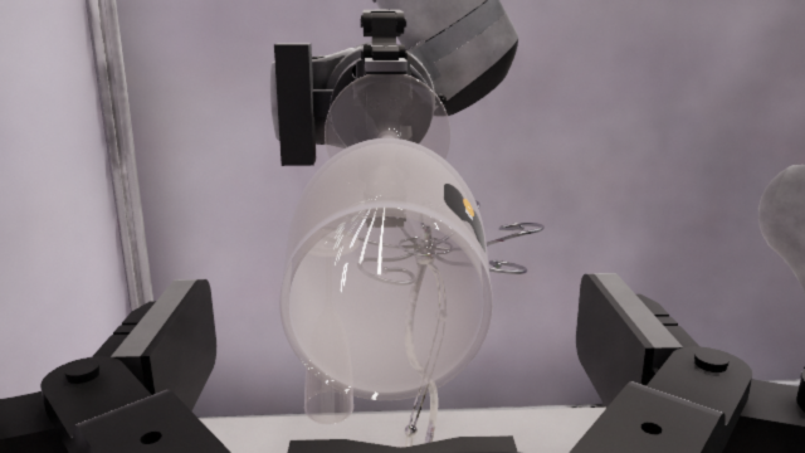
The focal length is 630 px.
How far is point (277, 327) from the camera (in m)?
0.962
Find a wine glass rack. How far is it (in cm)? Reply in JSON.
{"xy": [540, 228], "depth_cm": 64.8}
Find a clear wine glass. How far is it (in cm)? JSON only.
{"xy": [375, 242], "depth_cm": 23.6}
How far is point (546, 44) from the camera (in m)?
0.851
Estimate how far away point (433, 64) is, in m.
0.548
